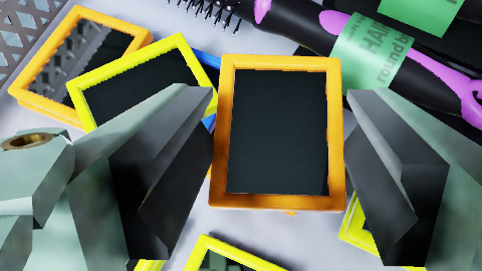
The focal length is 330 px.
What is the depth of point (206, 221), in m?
0.135
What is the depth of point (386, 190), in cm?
7.0
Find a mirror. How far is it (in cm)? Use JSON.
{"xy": [345, 218], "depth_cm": 12.9}
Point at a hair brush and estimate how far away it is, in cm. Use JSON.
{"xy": [433, 84], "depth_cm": 13.4}
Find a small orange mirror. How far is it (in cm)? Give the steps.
Pixel: (258, 143)
Opposite edges: (215, 131), (343, 135)
Size in the image = √((343 - 215)² + (135 - 131)²) = 128 px
Physical size ≈ 4.1 cm
Depth = focal length · physical size / size in the image = 330 · 4.1 / 128 = 10.6 cm
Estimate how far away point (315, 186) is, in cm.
10.0
